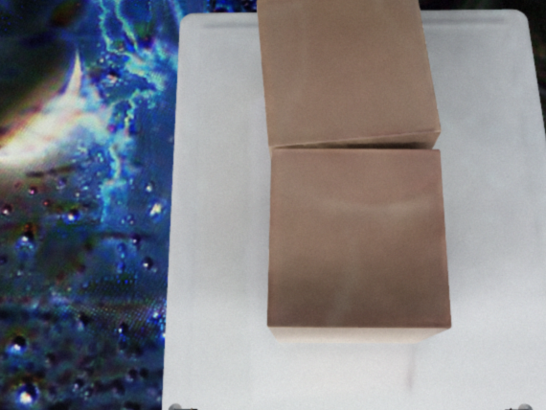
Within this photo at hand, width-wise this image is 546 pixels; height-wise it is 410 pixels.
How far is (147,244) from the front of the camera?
451mm

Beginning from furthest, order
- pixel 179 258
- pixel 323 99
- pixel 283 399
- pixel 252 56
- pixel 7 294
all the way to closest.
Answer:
pixel 7 294 > pixel 252 56 > pixel 179 258 > pixel 283 399 > pixel 323 99

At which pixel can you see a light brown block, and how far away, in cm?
[358, 222], 17.8 cm

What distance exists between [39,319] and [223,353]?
0.263 meters

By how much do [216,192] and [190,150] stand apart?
23 millimetres

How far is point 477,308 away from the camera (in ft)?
0.742

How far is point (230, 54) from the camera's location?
270 millimetres

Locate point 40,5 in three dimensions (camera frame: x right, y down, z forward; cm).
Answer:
(-20.8, -17.9, 52.6)

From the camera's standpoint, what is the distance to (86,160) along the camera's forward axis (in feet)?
1.564

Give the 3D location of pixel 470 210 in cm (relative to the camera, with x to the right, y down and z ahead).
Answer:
(8.5, 0.2, 23.9)

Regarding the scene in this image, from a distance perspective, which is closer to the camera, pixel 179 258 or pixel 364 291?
pixel 364 291

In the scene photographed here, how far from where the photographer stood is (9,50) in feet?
1.685

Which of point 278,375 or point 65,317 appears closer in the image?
point 278,375

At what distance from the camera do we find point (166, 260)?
1.462 feet

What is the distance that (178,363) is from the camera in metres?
0.227

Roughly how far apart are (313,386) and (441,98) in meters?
0.140

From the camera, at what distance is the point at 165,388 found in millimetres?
225
